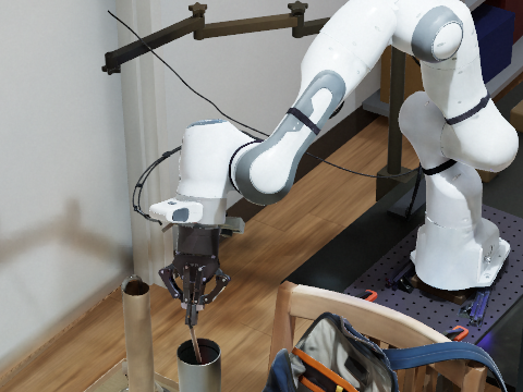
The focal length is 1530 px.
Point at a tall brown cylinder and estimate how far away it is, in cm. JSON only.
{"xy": [143, 380], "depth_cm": 282.9}
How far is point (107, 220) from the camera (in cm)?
433.2
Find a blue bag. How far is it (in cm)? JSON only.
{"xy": [354, 365], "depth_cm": 294.6}
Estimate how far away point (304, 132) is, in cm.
256.8
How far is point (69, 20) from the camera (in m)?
3.909
